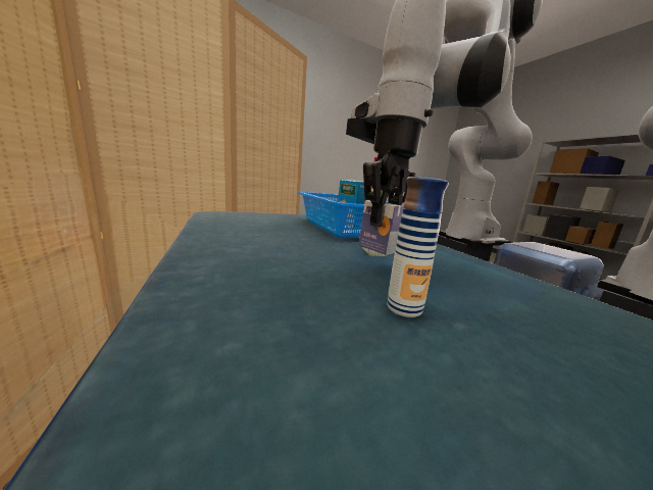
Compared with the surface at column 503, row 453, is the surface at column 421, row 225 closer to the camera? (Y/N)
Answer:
N
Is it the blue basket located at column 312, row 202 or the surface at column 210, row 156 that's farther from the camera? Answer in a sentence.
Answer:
The surface at column 210, row 156 sits farther back.
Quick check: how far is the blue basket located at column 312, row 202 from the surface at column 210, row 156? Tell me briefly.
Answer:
About 0.710 m.
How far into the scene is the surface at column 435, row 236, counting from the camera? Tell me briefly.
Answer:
Roughly 0.279 m from the viewpoint.
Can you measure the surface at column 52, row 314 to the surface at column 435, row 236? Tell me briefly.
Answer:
Just about 1.255 m.
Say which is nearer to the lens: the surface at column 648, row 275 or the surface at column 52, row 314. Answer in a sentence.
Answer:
That would be the surface at column 648, row 275.
